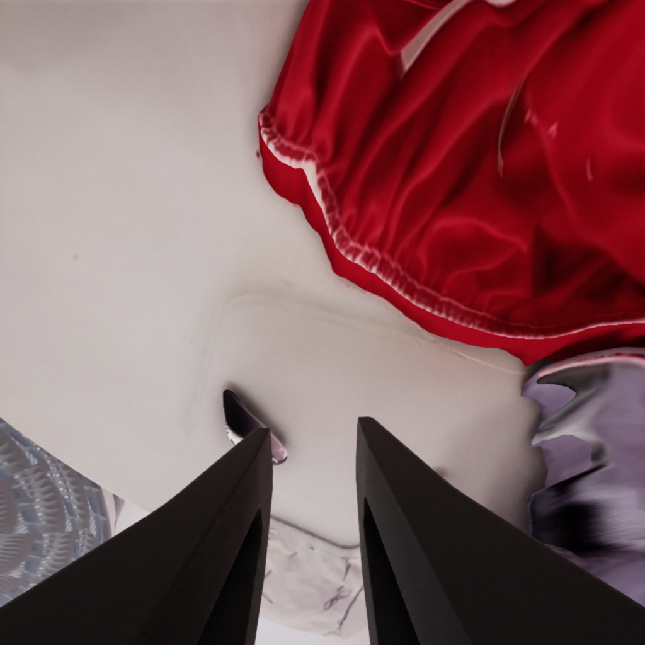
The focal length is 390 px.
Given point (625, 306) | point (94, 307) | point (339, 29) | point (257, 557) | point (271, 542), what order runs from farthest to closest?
point (271, 542) → point (94, 307) → point (625, 306) → point (339, 29) → point (257, 557)

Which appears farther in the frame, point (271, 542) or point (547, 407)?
point (271, 542)

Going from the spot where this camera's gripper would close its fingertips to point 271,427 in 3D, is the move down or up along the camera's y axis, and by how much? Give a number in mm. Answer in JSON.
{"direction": "down", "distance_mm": 24}

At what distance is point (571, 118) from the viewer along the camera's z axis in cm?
13.2

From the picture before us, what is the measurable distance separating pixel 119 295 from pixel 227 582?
0.438 ft

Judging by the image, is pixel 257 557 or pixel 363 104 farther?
pixel 363 104

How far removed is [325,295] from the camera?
0.17 metres

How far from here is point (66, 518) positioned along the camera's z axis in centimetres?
57.1

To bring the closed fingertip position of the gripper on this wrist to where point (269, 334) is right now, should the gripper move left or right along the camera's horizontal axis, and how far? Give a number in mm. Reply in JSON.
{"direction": "left", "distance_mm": 21}

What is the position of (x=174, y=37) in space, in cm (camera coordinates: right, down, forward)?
(-5.0, -9.7, 13.3)

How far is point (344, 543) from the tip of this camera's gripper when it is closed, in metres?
0.17

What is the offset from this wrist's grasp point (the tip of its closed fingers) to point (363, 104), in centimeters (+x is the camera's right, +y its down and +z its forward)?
(1.5, -9.7, 4.7)

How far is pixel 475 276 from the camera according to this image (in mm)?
156

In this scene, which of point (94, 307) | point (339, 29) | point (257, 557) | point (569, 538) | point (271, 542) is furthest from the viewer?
point (271, 542)

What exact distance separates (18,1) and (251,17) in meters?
0.07

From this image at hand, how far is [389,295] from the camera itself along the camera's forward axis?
0.541 ft

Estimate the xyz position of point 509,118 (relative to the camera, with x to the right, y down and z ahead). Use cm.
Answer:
(6.5, -7.1, 13.6)

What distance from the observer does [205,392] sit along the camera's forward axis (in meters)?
0.18

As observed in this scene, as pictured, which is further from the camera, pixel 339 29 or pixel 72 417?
pixel 72 417

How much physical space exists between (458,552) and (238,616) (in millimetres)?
44

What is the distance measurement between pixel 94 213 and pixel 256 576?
144mm

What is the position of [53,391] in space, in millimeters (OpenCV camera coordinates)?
(-121, 31, 177)

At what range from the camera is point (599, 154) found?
0.460ft

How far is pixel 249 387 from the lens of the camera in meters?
0.18

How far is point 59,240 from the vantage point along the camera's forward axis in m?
0.15

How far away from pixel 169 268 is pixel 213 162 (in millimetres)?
46

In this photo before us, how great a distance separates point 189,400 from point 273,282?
69mm
